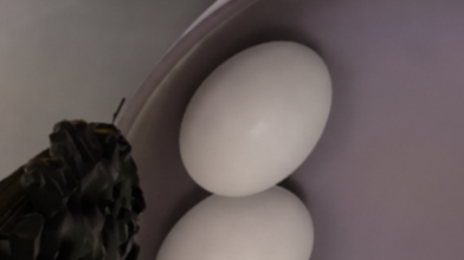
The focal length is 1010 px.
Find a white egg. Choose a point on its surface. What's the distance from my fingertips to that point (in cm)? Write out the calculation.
Where the fingertips would meet: pixel (374, 181), depth ≈ 10.0 cm
White egg: pixel (239, 106), depth ≈ 32.8 cm
Ahead = object depth − fingertip depth = 32.8 − 10.0 = 22.8 cm
Right of the fingertips ≈ -4.6 cm
Down from the fingertips ≈ 1.6 cm
Straight-line distance = √(ahead² + right² + down²) = √(22.8² + (-4.6)² + 1.6²) = 23.3 cm
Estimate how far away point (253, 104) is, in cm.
32.7
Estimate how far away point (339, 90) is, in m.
0.374
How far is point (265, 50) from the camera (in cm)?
33.9
